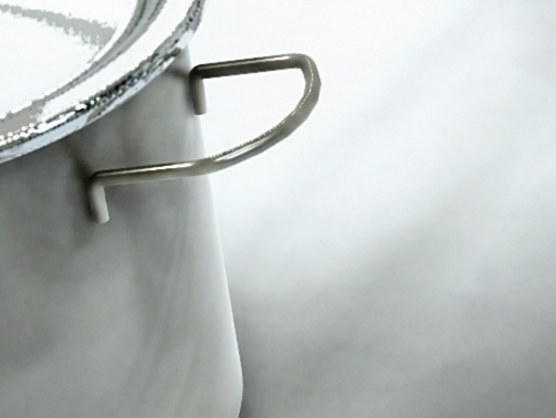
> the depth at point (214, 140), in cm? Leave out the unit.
62.1
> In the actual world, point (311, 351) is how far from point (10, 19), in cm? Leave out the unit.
7.9
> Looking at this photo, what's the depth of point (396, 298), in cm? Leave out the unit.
56.8
